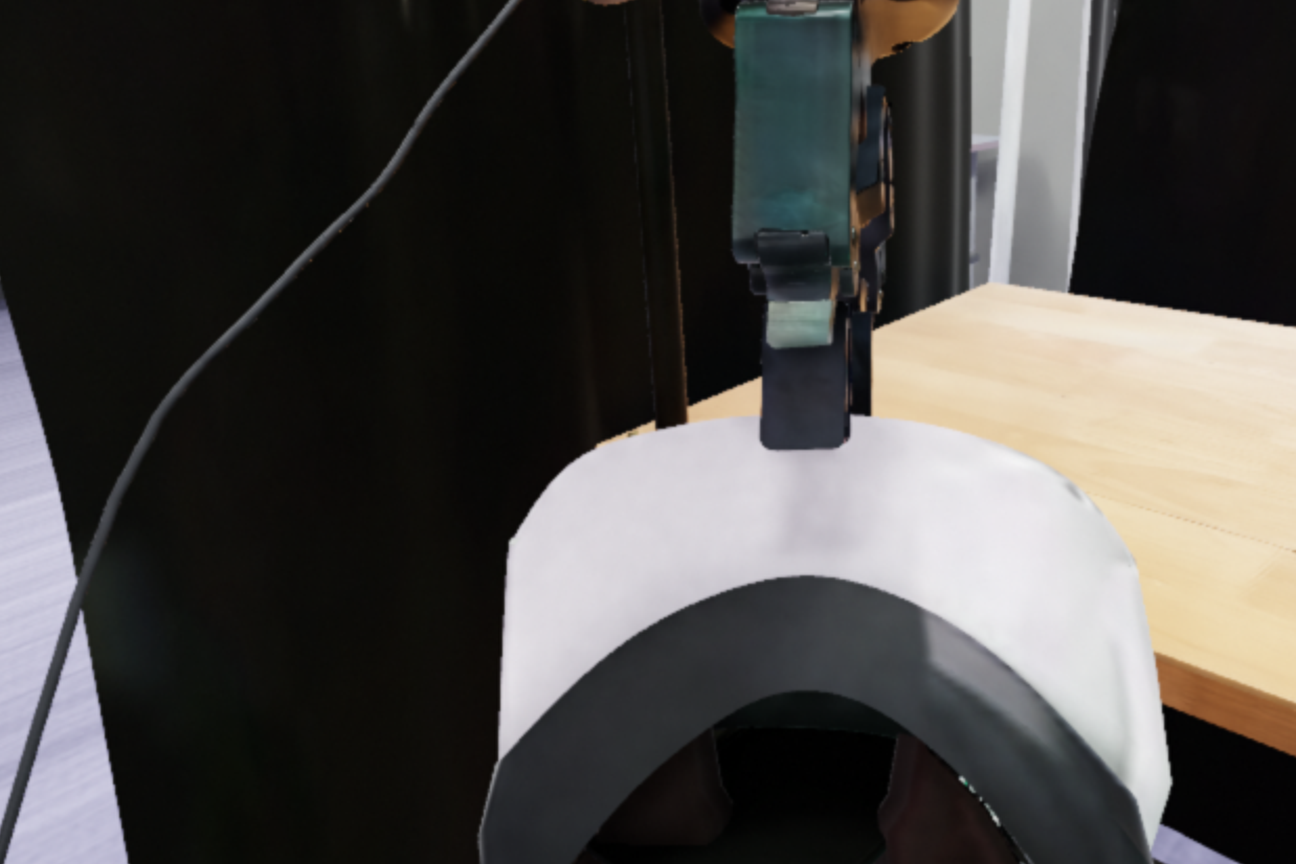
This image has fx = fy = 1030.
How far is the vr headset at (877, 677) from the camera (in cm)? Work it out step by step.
Physical size ≈ 16.9 cm
Opposite edges: (500, 677), (1157, 677)
Size in pixels = 1157 - 500 = 657 px
Depth = focal length × physical size / size in pixels = 1030 × 16.9 / 657 = 26.5 cm
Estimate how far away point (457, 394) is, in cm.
71.7
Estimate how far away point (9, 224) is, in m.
0.46
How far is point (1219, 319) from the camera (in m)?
1.01
